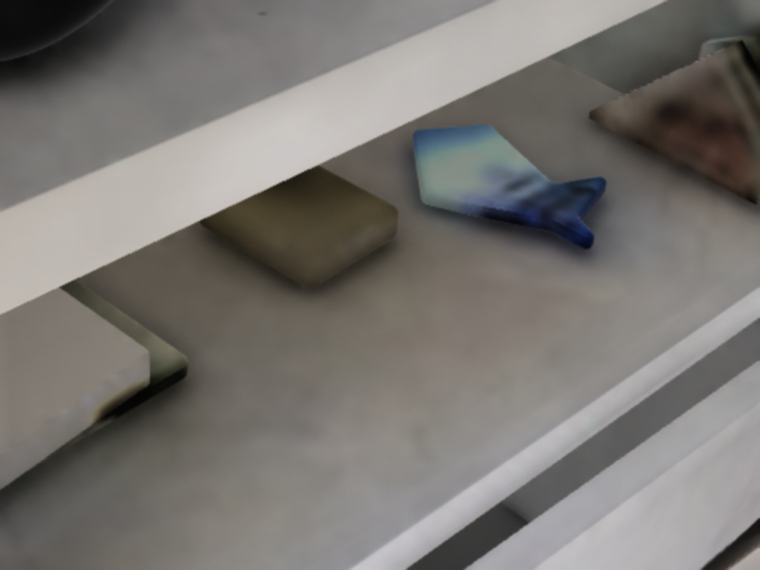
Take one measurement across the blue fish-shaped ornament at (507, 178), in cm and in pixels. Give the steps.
True size ≈ 8.7 cm
Opposite edges: (414, 152), (595, 203)
Size in pixels = √((595 − 414)² + (203 − 152)²) = 188 px
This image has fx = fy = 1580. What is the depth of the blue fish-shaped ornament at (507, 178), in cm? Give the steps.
Depth = focal length × true size ÷ size in pixels = 1580 × 8.7 ÷ 188 = 73.1 cm
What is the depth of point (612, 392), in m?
0.62
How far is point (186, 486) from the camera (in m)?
0.56
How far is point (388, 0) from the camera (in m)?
0.43
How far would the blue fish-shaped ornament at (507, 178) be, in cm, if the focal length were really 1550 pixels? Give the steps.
Depth = focal length × true size ÷ size in pixels = 1550 × 8.7 ÷ 188 = 71.7 cm
